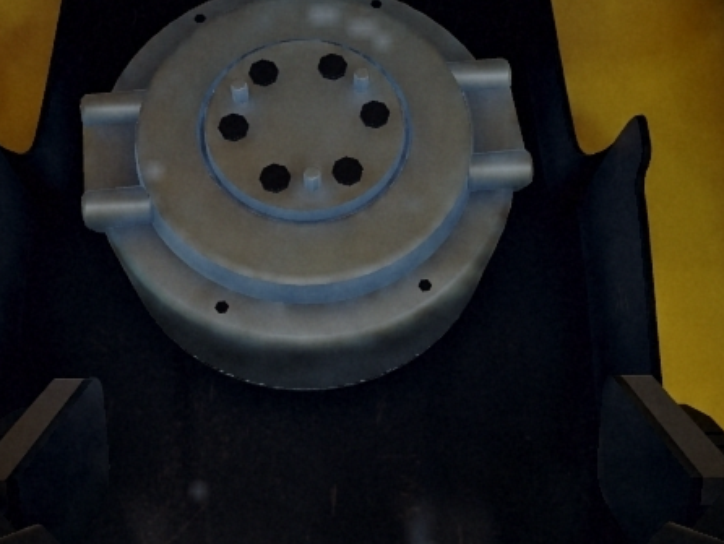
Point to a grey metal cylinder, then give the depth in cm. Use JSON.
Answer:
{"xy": [215, 163], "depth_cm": 17.4}

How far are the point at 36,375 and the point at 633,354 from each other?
135mm

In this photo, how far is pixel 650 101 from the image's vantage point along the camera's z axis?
0.831ft

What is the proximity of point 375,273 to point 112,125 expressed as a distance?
6.7 centimetres

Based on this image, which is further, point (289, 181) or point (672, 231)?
point (672, 231)

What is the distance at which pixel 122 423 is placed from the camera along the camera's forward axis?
199 millimetres

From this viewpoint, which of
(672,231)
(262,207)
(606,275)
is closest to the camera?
(262,207)

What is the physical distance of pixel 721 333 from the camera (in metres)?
0.23

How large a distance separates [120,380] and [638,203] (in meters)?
0.12

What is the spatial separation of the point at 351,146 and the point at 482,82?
1.43 inches

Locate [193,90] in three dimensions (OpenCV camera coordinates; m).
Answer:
(-0.037, -0.040, 0.183)

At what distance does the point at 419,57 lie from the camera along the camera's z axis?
18.9 centimetres

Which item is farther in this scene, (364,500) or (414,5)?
(414,5)

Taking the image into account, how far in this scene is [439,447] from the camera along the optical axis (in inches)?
7.99

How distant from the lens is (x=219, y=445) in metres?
0.20

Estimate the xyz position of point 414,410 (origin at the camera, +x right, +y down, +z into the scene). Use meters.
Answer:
(0.013, 0.033, 0.206)

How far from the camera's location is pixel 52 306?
0.672 feet

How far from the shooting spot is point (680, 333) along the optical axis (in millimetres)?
225
